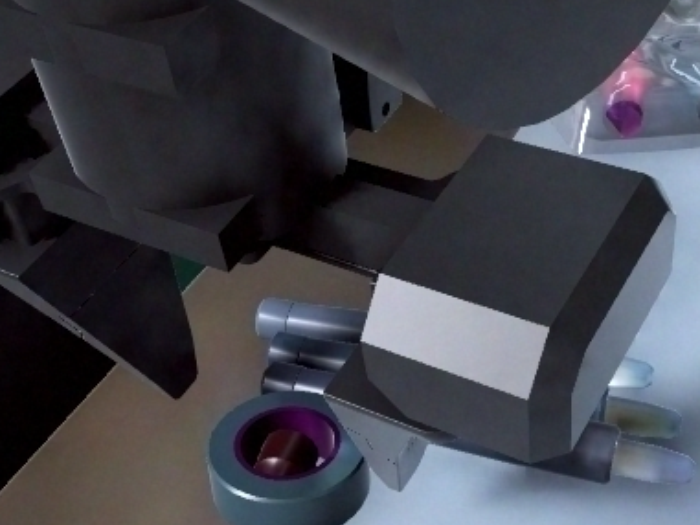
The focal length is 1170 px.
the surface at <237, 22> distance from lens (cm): 20.3
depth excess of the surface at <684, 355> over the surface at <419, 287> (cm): 15.8
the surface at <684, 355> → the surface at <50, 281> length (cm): 19.7
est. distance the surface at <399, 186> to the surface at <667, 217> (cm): 5.6
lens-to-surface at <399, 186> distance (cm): 24.8
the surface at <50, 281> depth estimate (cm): 28.0
